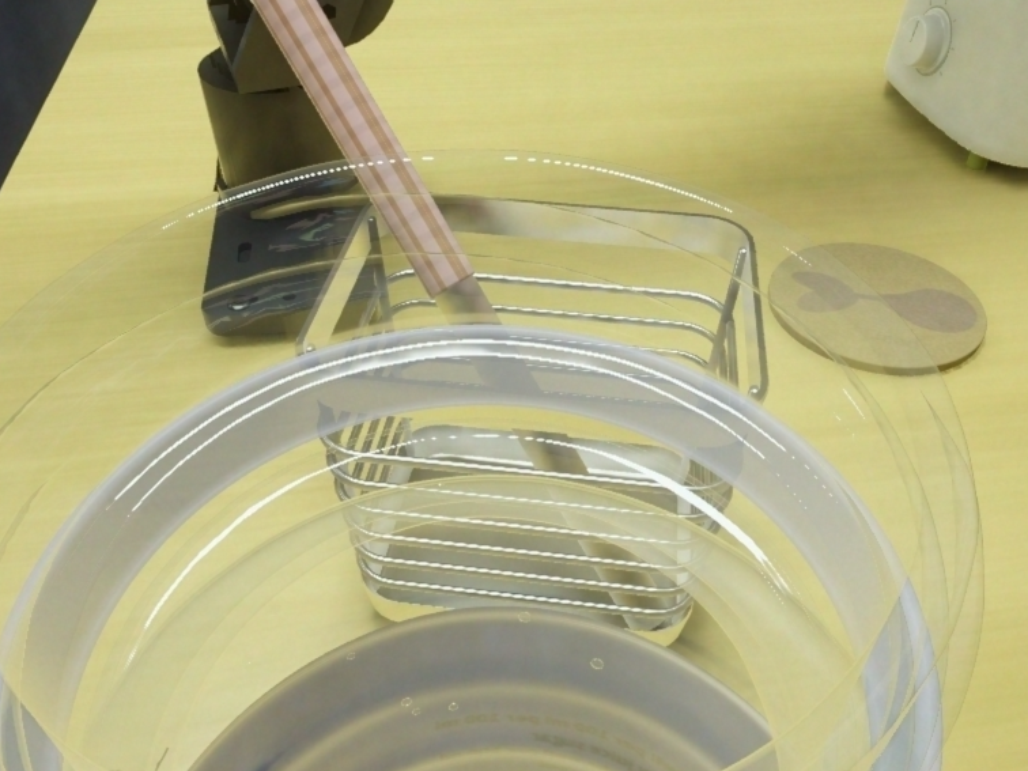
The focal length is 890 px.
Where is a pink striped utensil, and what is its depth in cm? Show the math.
Pixel: (306, 33)
Opposite edges: (305, 89), (352, 61)
Span in the image = √((352 - 305)² + (89 - 61)²) = 55 px
True span ≈ 1.4 cm
Distance from the camera = focal length × true span / span in the image = 890 × 1.4 / 55 = 22.7 cm
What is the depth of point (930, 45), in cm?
47.2
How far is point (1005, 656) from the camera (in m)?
0.265
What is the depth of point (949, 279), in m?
0.396
